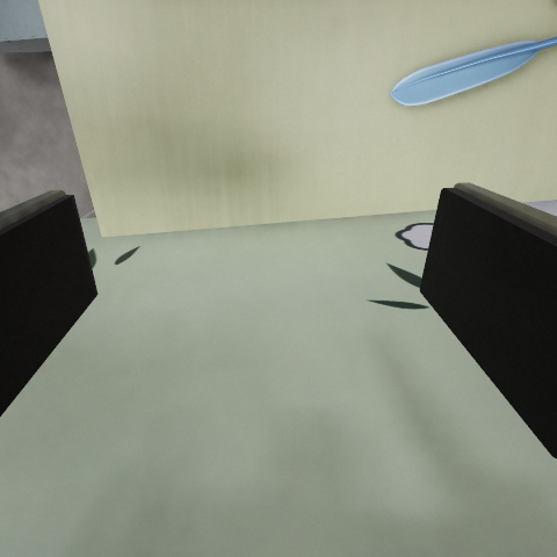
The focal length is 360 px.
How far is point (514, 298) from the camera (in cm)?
6.2
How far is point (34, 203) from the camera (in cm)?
7.9
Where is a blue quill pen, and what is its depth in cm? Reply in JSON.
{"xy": [435, 77], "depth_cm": 33.0}
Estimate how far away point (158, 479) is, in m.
0.132
